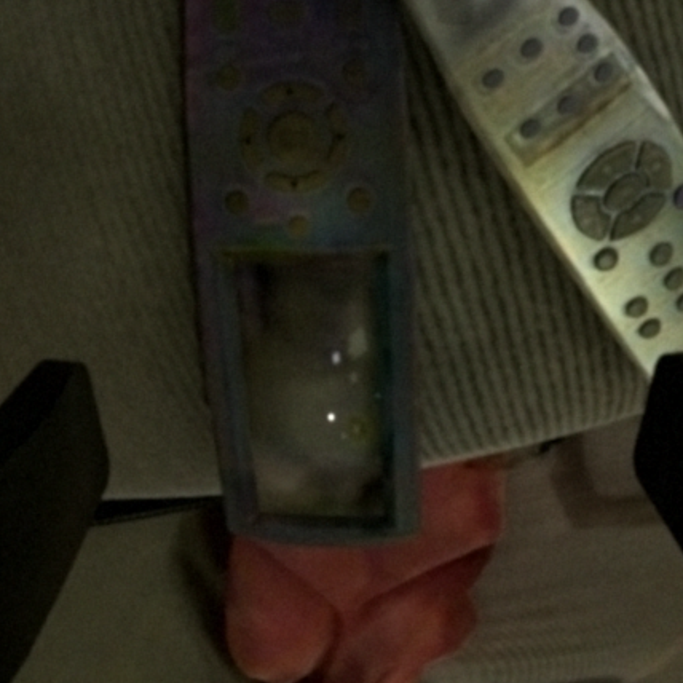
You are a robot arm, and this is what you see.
What is the depth value of the silver remote control @ (666, 265) (centimetres)?
Answer: 15.0cm
Please tell me the depth of the surface at (428, 653) as seen from the camera. I need it in centimetres.
Answer: 67.3cm
Depth of the surface at (519, 334) from the viewer (centimetres)?
Answer: 18.9cm
How far does the camera sit from the surface at (672, 548) (centimetres)?
Answer: 62.7cm
What distance separates the silver remote control @ (666, 265) from the surface at (450, 244) (centimetres)?
Answer: 6.3cm
Kindly provide the distance between the surface at (519, 334) and the surface at (428, 653). I need it in centimetres.
Answer: 62.2cm
the depth at the surface at (165, 59) (centimetres)?
Answer: 15.3cm
What's the depth of the surface at (90, 329) in this frame (centimetres)?
Answer: 19.8cm
